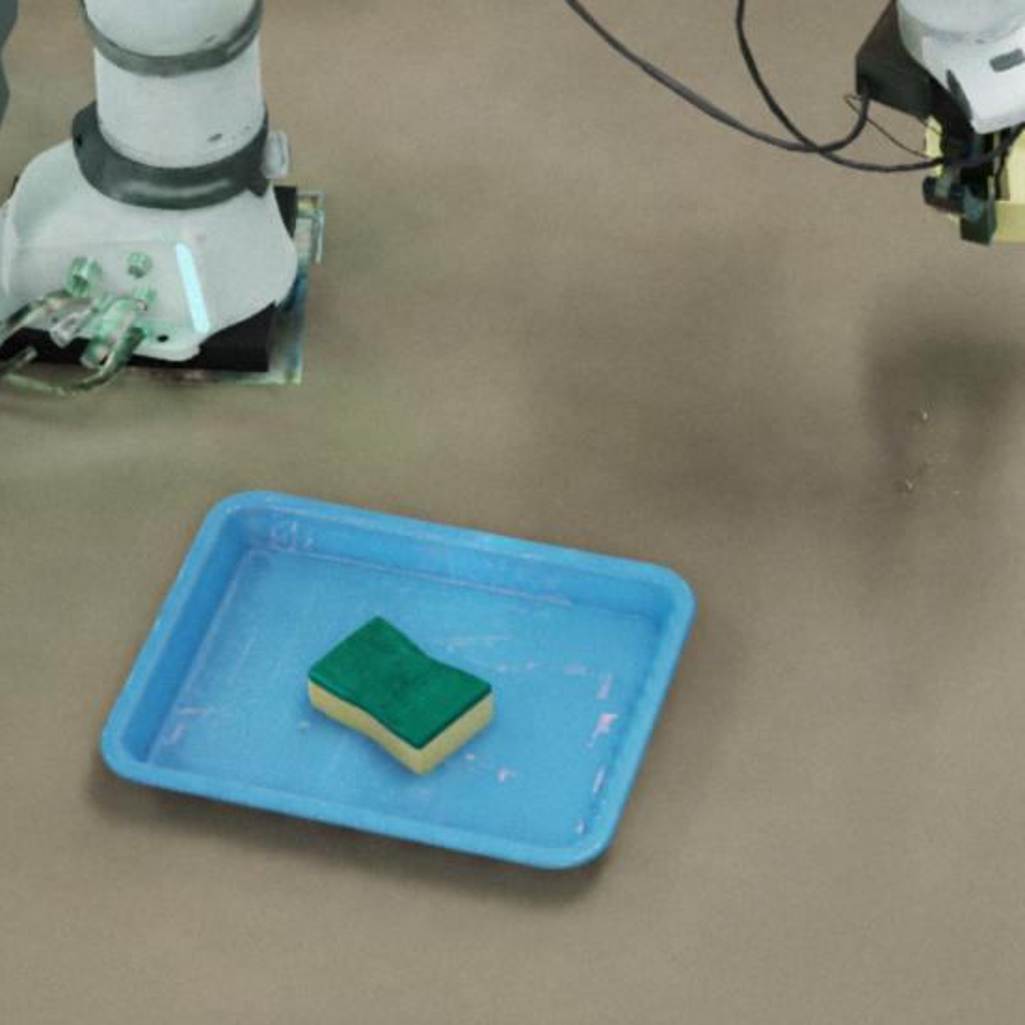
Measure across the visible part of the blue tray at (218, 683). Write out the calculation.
Actual size ≈ 33.0 cm
Edges: (156, 623), (652, 727)
Apparent size = √((652 - 156)² + (727 - 623)²) = 507 px
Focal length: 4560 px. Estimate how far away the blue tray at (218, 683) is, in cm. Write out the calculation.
Depth = focal length · actual size / apparent size = 4560 · 33.0 / 507 = 296.8 cm
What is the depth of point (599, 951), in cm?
276.2
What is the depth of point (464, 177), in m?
3.274
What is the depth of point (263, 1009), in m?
2.743
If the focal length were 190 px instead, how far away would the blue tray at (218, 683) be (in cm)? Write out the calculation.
Depth = focal length · actual size / apparent size = 190 · 33.0 / 507 = 12.4 cm
